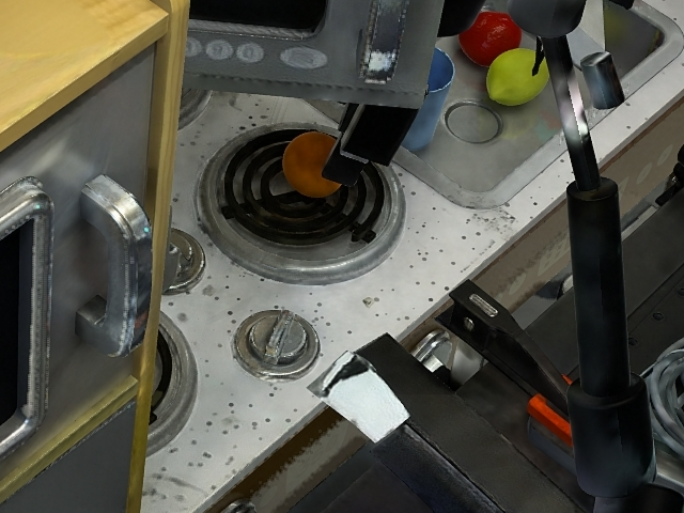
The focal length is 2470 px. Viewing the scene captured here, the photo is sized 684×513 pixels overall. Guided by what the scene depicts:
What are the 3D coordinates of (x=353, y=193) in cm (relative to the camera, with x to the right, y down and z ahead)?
(0.7, -4.1, 159.8)

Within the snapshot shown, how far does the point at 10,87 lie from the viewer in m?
1.023

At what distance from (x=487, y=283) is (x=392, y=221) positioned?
0.261 feet

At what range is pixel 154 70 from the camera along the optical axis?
42.98 inches

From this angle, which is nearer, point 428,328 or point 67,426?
point 67,426

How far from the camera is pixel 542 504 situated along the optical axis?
1284mm

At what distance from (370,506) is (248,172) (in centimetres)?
36.9

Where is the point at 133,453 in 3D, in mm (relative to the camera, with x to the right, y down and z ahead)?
(-110, 104, 1300)

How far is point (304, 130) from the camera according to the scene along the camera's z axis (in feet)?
5.295

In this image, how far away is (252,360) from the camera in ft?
4.915

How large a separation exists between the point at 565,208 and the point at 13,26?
26.34 inches

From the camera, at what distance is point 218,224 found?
156.0cm

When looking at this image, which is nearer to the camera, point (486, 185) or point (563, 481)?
point (563, 481)

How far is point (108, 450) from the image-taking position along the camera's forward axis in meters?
1.275

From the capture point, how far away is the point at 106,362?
1.222 m

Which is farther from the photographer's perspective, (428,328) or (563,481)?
(428,328)

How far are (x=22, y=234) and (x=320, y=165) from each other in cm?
49.8
